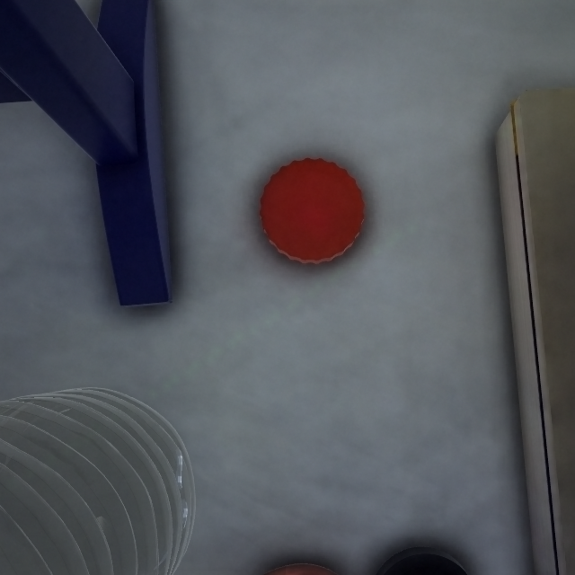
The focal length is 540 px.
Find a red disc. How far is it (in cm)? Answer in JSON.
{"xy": [292, 201], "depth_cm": 16.5}
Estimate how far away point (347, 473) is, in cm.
16.3
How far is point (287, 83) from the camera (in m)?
0.176
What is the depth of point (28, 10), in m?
0.092
